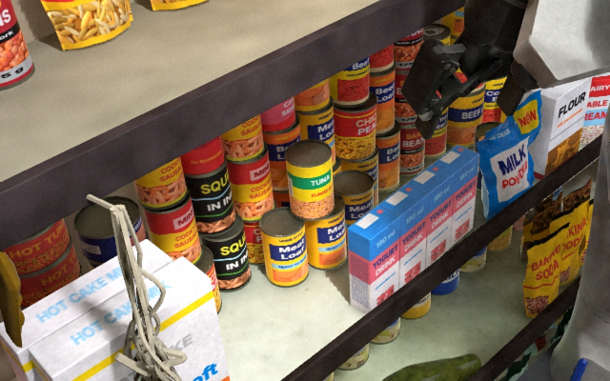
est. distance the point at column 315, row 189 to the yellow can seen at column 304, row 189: 0.5 in
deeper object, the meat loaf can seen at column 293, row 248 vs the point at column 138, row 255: the meat loaf can seen at column 293, row 248
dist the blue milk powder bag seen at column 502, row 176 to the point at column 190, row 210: 15.7 in
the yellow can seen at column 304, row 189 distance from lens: 32.2 in
